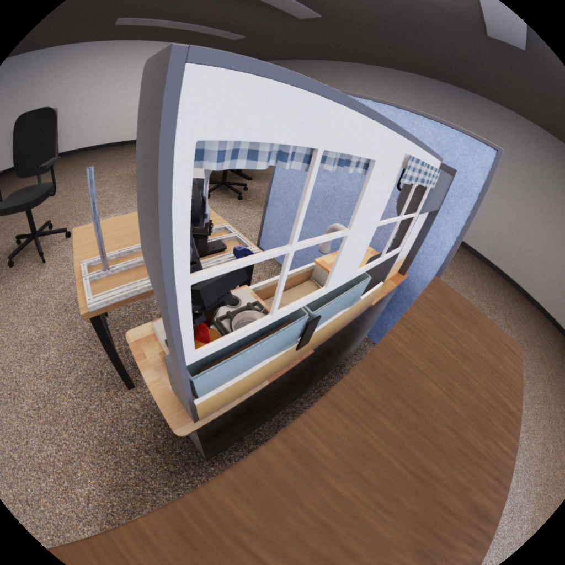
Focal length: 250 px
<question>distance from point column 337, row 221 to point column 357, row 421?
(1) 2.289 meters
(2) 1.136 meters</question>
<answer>2</answer>
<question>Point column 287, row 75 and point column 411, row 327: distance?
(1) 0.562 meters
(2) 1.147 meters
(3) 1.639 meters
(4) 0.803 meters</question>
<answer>1</answer>
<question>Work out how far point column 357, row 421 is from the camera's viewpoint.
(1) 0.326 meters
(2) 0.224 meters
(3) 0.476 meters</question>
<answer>1</answer>
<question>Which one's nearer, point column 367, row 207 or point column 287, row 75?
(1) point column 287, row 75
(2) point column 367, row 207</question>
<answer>1</answer>
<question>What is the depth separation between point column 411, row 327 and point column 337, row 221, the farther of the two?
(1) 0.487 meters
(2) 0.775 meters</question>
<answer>2</answer>
